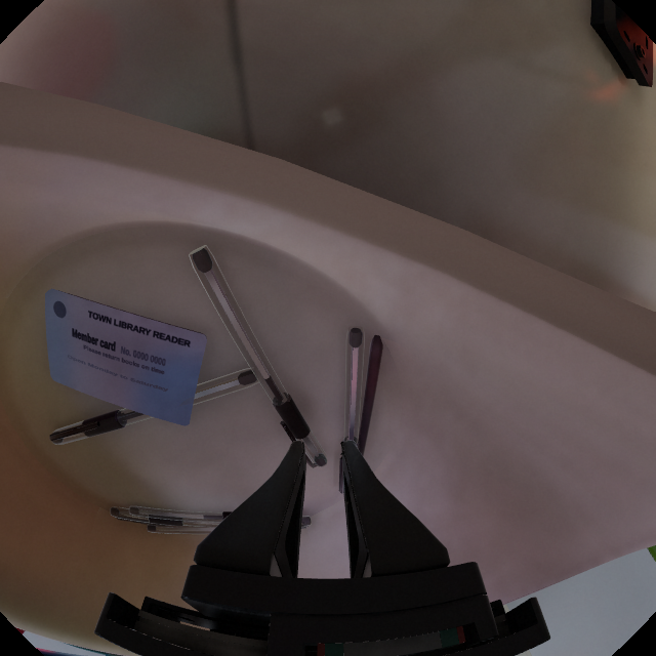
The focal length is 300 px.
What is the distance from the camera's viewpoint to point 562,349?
0.058 ft

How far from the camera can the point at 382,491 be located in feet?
0.27

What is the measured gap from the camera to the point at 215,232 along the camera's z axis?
0.317 ft

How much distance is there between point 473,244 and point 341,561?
0.27 meters

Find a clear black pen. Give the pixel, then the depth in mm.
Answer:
[354,379], 146 mm

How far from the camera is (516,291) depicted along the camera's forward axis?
21mm

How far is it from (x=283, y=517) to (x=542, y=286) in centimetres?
8.1

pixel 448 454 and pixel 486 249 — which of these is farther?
pixel 448 454

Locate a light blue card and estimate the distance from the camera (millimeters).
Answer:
(125,370), 116 millimeters

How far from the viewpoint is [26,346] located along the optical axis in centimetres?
10.0

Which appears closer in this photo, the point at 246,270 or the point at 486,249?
the point at 486,249

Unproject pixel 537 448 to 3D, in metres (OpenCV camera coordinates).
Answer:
(0.064, 0.037, 0.070)

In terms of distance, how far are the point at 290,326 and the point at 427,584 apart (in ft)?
0.36

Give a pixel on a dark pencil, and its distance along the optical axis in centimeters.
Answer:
(373, 361), 14.7 centimeters

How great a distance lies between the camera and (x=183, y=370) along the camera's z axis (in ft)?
0.41

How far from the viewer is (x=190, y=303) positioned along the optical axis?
0.12 m

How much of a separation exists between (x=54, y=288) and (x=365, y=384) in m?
0.16

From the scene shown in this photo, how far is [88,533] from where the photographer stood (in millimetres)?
148

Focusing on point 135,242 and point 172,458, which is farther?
point 172,458

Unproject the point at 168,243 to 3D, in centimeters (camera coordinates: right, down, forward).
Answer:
(-6.1, -3.2, 9.9)
